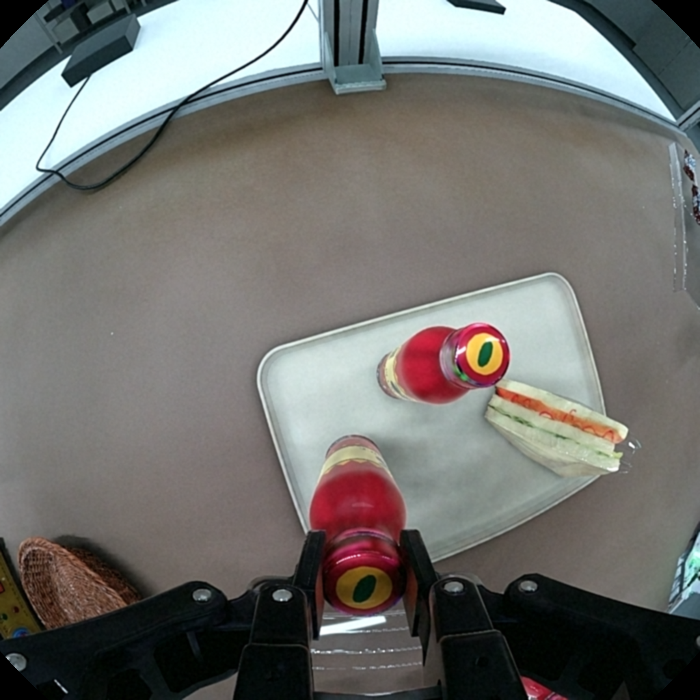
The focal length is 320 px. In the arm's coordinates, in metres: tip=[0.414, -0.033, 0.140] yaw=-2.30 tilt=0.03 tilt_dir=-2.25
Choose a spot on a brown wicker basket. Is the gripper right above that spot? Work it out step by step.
Brown wicker basket: pixel (72, 561)
Spot straight below the gripper: (350, 471)
Gap right in the picture ≈ -0.327 m
Gap up in the picture ≈ -0.161 m
Picture right, in the arm's axes = (cos(yaw), sin(yaw)) = (cos(-2.30), sin(-2.30)) = (-0.666, -0.746)
Picture up, in the arm's axes = (-sin(yaw), cos(yaw)) = (0.746, -0.666)
Move = gap right × picture right + gap up × picture up = -0.327 × (-0.666, -0.746) + (-0.161) × (0.746, -0.666) = (0.098, 0.351) m
Goal = tip + move = (0.414, -0.033) + (0.098, 0.351) = (0.512, 0.318) m
Length of the move = √(0.098² + 0.351²) = 0.364 m
Lined up (within 0.02 m)? 0.364 ≥ 0.02, so no
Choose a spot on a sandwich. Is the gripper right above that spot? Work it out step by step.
Sandwich: pixel (569, 442)
Spot straight below the gripper: (350, 471)
Gap right in the picture ≈ 0.197 m
Gap up in the picture ≈ 0.007 m
Picture right, in the arm's axes = (cos(yaw), sin(yaw)) = (cos(-2.30), sin(-2.30)) = (-0.666, -0.746)
Picture up, in the arm's axes = (-sin(yaw), cos(yaw)) = (0.746, -0.666)
Move = gap right × picture right + gap up × picture up = 0.197 × (-0.666, -0.746) + 0.007 × (0.746, -0.666) = (-0.126, -0.152) m
Goal = tip + move = (0.414, -0.033) + (-0.126, -0.152) = (0.288, -0.185) m
Length of the move = √((-0.126)² + (-0.152)²) = 0.197 m
Lined up (within 0.02 m)? 0.197 ≥ 0.02, so no
